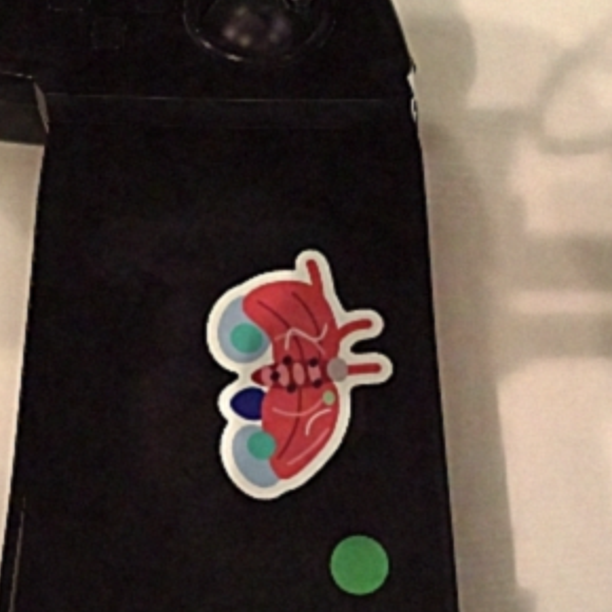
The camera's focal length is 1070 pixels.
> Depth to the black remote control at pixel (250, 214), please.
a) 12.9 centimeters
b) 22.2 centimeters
b) 22.2 centimeters
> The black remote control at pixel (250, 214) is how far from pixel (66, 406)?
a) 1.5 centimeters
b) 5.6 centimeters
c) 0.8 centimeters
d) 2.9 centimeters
b) 5.6 centimeters
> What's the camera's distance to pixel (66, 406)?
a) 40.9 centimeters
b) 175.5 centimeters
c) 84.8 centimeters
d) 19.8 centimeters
d) 19.8 centimeters
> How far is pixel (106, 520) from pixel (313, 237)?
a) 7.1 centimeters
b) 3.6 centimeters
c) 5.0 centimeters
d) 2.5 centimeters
a) 7.1 centimeters
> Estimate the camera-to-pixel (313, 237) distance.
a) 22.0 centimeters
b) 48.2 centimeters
a) 22.0 centimeters
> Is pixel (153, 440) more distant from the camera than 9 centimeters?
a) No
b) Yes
b) Yes
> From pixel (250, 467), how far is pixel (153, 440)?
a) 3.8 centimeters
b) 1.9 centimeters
b) 1.9 centimeters
